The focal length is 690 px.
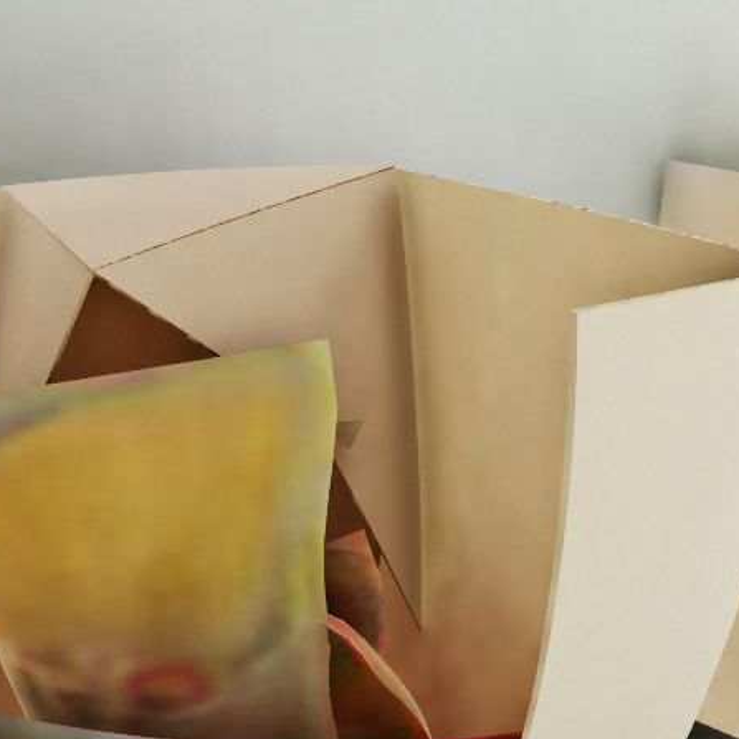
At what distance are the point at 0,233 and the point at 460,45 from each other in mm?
112

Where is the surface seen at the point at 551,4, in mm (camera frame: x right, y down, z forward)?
(49, -87, 149)

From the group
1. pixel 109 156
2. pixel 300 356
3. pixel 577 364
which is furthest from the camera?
pixel 109 156

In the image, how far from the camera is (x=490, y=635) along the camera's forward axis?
71 mm

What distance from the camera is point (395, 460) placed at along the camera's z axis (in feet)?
0.287

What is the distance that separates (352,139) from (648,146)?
3.17 inches

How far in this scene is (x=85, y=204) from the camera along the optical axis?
0.255ft

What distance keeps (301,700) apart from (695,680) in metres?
0.040

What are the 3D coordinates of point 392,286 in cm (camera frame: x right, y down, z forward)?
(0.3, -1.1, 9.4)

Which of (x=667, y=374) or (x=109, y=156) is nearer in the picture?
(x=667, y=374)

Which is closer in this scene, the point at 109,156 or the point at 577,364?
the point at 577,364

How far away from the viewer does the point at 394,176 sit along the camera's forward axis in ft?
0.335

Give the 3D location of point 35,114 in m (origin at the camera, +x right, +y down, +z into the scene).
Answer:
(-0.069, -0.056, 0.129)

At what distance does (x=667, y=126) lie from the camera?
16.7cm

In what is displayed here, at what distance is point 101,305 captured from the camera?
10.0cm

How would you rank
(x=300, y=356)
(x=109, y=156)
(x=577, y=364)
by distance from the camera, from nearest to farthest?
(x=577, y=364)
(x=300, y=356)
(x=109, y=156)

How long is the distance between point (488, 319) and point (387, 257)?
1.11 inches

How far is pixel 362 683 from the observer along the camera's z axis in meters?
0.068

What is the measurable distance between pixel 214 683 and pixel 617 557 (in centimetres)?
4.4

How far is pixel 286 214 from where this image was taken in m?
0.078

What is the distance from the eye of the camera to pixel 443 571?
0.085m

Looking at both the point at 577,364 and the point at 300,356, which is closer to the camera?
the point at 577,364
